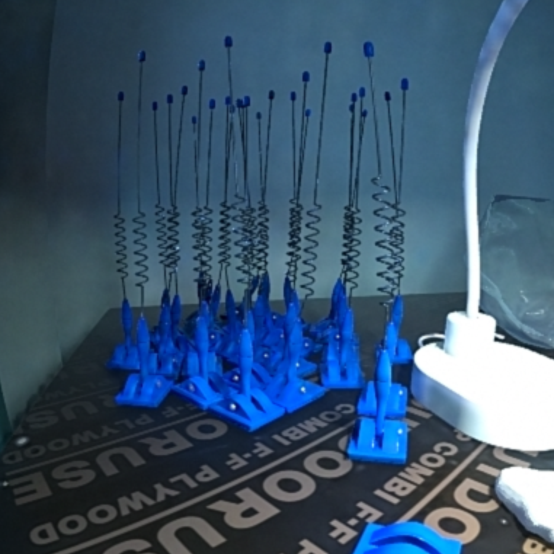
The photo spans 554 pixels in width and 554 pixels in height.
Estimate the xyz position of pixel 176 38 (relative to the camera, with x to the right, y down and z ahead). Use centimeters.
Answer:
(-15.3, -36.1, 58.7)

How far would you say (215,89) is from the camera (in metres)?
0.612

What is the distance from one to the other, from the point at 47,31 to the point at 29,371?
19.27 inches

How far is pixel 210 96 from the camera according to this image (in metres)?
0.612

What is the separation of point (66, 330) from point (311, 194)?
43.7 centimetres

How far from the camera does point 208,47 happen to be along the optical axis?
0.598 meters

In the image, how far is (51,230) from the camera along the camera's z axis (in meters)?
0.604

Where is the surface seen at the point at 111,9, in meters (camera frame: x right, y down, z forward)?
(-0.257, -0.415, 0.560)

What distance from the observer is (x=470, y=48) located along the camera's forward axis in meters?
0.663

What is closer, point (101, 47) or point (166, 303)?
point (166, 303)

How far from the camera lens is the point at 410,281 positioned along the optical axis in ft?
2.347

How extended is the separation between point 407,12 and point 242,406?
2.263 feet

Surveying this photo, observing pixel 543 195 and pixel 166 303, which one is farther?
pixel 543 195

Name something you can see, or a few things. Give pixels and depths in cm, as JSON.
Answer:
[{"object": "white desk lamp", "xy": [531, 412], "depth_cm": 22.5}, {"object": "blue toy", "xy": [380, 432], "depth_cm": 24.7}, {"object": "clear plastic bag", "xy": [524, 255], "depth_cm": 47.7}]

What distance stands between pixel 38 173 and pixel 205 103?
0.264m

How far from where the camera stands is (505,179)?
71.6 cm

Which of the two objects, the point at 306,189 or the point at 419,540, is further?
the point at 306,189

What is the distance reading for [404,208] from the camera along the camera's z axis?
2.270ft
